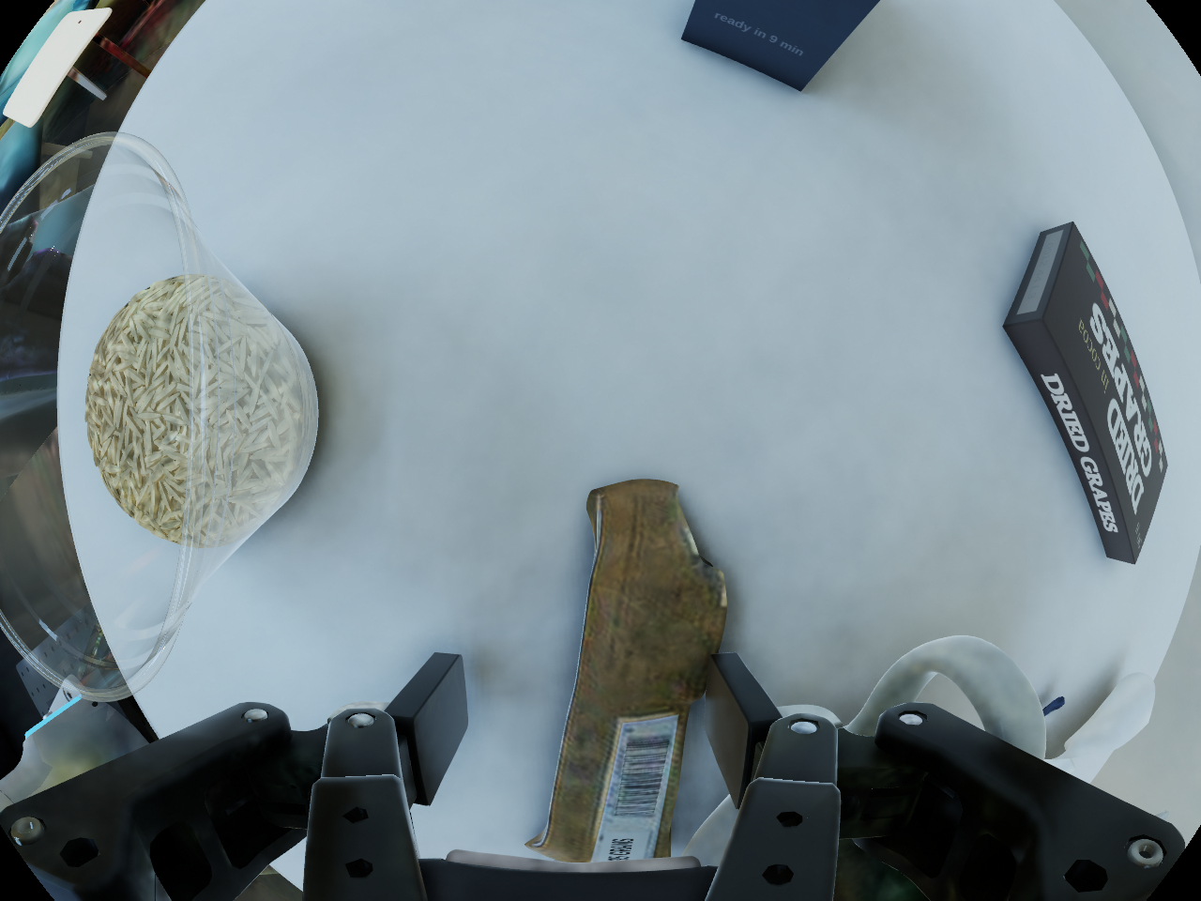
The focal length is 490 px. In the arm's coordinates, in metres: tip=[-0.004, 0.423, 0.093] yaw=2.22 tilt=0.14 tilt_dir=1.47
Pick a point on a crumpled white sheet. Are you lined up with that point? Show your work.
Crumpled white sheet: pixel (1055, 761)
Going straight down, the gripper lands at: (584, 676)
Error right in the image: about 0.251 m
Error up in the image: about -0.110 m
Image right, in the arm's axes = (cos(yaw), sin(yaw)) = (cos(2.22), sin(2.22)) = (-0.605, 0.797)
Image up, in the arm's axes = (-sin(yaw), cos(yaw)) = (-0.797, -0.605)
Move = error right * image right + error up * image up = 0.251 * (-0.605, 0.797) + (-0.110) * (-0.797, -0.605) = (-0.064, 0.267) m
Target = tip + move = (-0.004, 0.423) + (-0.064, 0.267) = (-0.068, 0.690) m
Length of the move = sqrt((-0.064)^2 + 0.267^2) = 0.275 m
Lined up (within 0.02 m)? 0.275 >= 0.02, so no
